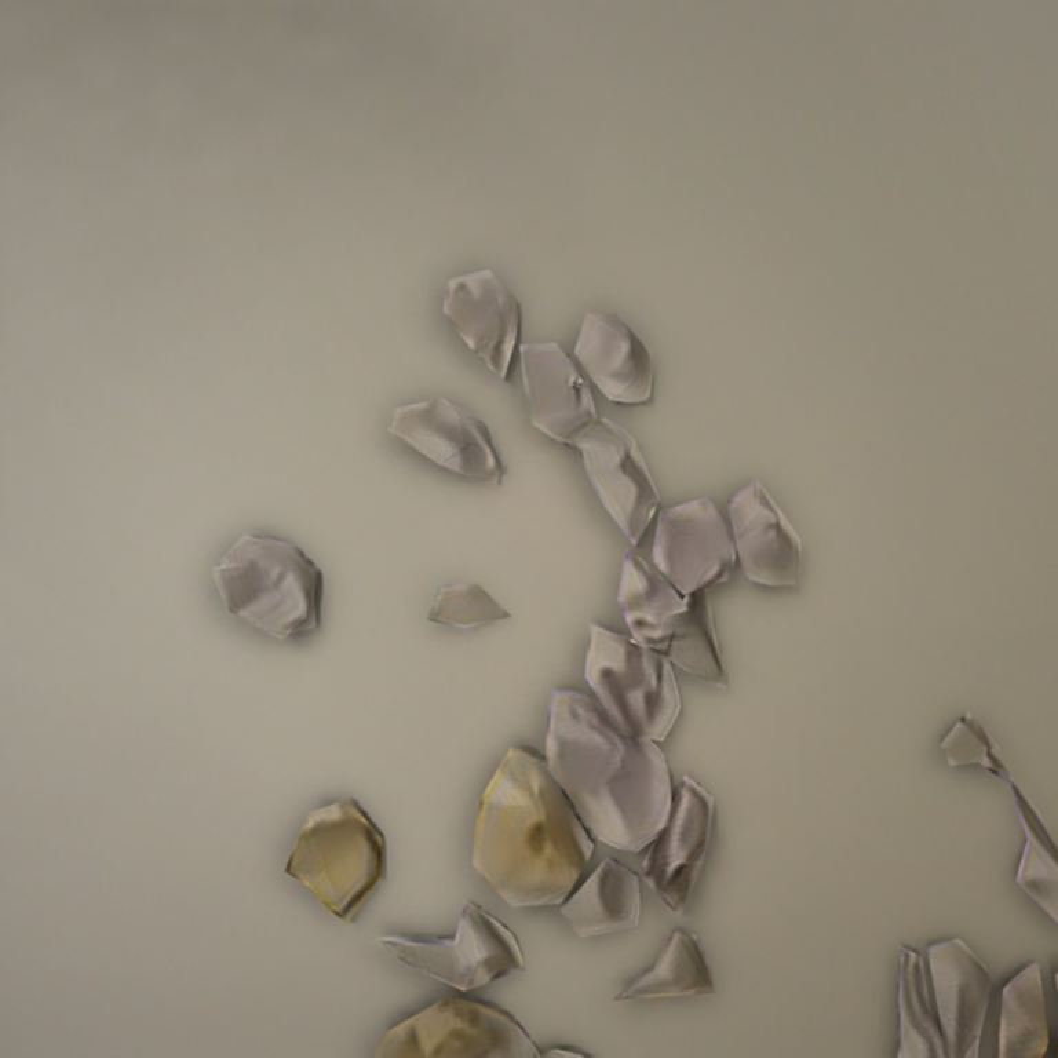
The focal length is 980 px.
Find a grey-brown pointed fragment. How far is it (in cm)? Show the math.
Location: (693, 650)
Edge pixels: (671, 646), (716, 638)
Size in the image = √((716 - 671)² + (646 - 638)²) = 46 px
True size ≈ 1.4 cm
Distance from the camera = focal length · true size / size in the image = 980 · 1.4 / 46 = 29.8 cm
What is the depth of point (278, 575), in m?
0.28
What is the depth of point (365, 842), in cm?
26.7
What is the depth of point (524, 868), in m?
0.26
